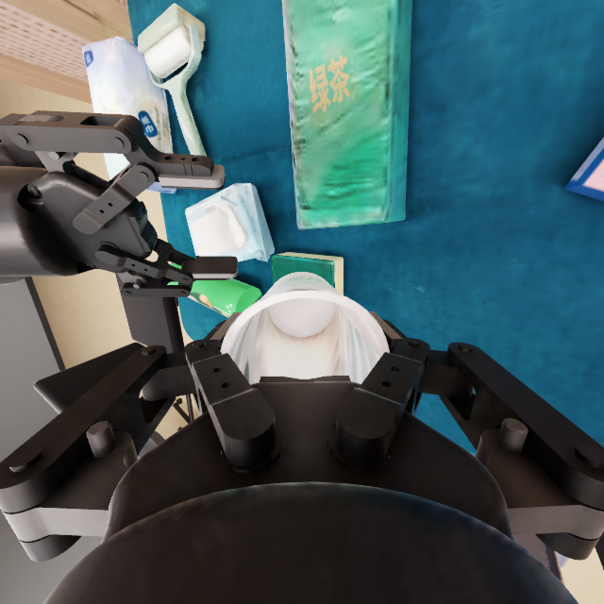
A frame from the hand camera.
**From the green box located at (367, 58), how far is the light green lint roller located at (173, 52)?**
Approx. 13.5in

**Estimate the distance that separates the light blue wipes pack located at (213, 226) and point (158, 377).**
Approx. 14.1in

**Find the depth of the light blue wipes pack located at (213, 226).**
Approx. 16.2in

**Which is the more distant of the light green lint roller located at (173, 52) and the green box located at (367, 58)?**
The light green lint roller

**Point (264, 153) and point (480, 371): which one is nearer to the camera?**
Point (480, 371)

**Can you see whether point (422, 346) or point (261, 154) is farther from the camera?**
Point (261, 154)

**Could you estimate how far point (158, 377) is from the camera?**
Approx. 3.9in

**Depth to point (298, 25), please.**
Approx. 8.8in

